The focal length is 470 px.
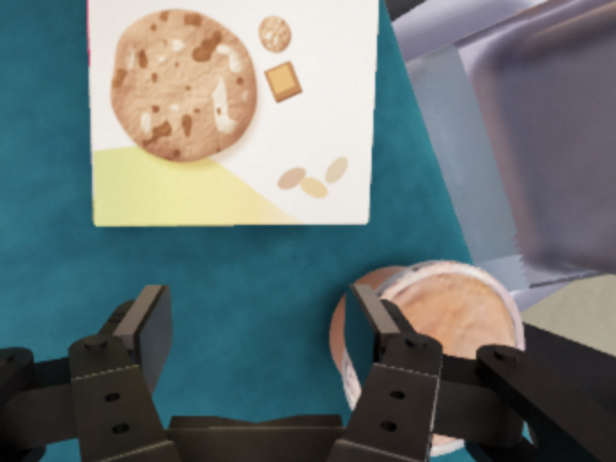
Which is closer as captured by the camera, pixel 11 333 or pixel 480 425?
pixel 480 425

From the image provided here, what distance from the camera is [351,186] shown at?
18.5 cm

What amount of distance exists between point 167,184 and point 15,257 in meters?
0.083

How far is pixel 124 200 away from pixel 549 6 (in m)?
0.387

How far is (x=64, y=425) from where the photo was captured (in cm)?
9.9

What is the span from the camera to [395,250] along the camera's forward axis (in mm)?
250

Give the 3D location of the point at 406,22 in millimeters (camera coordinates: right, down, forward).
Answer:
(123, -270, 627)

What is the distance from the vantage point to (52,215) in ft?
0.627

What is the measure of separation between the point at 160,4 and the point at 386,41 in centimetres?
12.0

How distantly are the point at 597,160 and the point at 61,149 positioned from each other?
35.6 centimetres

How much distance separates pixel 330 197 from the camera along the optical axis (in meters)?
0.182

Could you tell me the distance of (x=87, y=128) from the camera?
7.58 inches

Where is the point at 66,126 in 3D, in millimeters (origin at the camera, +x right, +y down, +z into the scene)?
(-102, -44, 190)

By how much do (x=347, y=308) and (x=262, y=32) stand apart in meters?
0.100

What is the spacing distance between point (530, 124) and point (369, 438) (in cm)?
38.8

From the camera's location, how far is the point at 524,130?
0.408 m

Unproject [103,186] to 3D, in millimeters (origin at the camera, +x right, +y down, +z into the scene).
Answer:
(-70, -15, 154)

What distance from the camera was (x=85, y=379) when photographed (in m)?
0.081

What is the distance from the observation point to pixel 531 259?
18.49 inches
